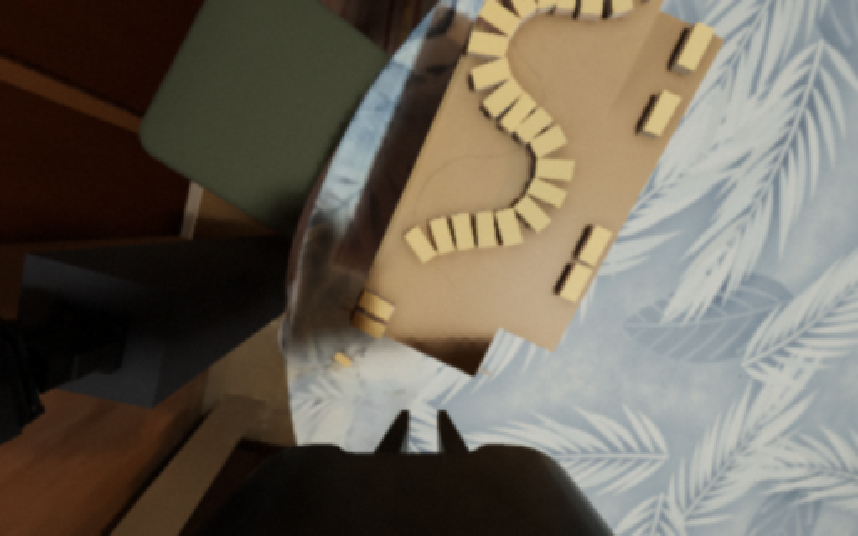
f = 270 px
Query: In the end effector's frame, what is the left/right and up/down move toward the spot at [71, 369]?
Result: The sideways and vertical offset from the gripper's axis to the spot at [71, 369] is 31.7 cm left and 4.0 cm down.
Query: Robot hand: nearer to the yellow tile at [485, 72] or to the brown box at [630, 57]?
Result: Relative to the fingertips, the closer of the yellow tile at [485, 72] and the brown box is the yellow tile.
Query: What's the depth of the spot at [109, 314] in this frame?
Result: As far as I can tell, the spot at [109, 314] is 27.9 cm from the camera.
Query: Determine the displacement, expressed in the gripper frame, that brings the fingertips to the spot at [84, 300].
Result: Seen from the gripper's frame, the fingertips reach the spot at [84, 300] by moving 35.4 cm left, 0.5 cm up and 14.9 cm forward.
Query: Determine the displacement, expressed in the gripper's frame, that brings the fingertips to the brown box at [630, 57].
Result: The fingertips will meet the brown box at [630, 57] after a gripper-frame move of 10.5 cm right, 17.7 cm up and 4.6 cm forward.
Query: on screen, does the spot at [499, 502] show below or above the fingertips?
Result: In the picture, the spot at [499, 502] is below the fingertips.
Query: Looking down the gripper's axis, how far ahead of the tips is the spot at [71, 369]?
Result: The approach-axis offset between the TCP and the spot at [71, 369] is 9.7 cm.
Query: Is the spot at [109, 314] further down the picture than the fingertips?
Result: No.
